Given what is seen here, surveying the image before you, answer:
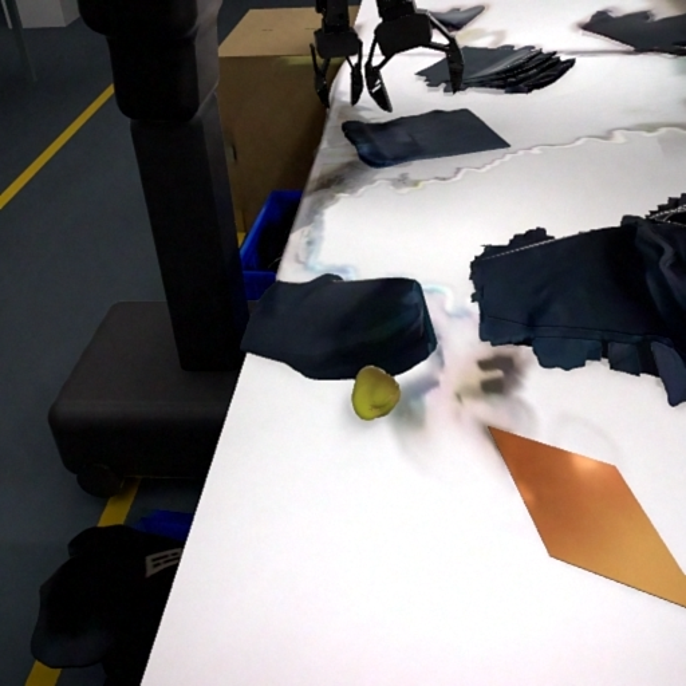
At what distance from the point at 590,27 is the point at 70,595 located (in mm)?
1853

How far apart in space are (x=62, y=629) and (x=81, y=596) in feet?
0.202

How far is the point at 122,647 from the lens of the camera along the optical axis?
51.12 inches

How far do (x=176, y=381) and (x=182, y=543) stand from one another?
432 mm

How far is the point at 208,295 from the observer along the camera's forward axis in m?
1.701

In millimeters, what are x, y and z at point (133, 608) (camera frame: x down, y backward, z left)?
(438, -1355, 345)

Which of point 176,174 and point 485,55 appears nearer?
point 176,174

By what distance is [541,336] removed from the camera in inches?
40.94

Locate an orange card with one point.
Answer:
[602, 536]

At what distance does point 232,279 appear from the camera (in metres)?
1.746

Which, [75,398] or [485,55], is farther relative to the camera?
[485,55]

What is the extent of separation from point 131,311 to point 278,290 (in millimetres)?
965

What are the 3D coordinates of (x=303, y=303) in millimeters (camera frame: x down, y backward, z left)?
(-54, -1131, 54)

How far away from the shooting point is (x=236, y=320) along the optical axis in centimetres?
178.4

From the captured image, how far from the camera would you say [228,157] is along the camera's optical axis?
2740 millimetres

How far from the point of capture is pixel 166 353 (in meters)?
1.885

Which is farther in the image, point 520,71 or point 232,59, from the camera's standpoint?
point 232,59

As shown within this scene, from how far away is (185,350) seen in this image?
1790mm
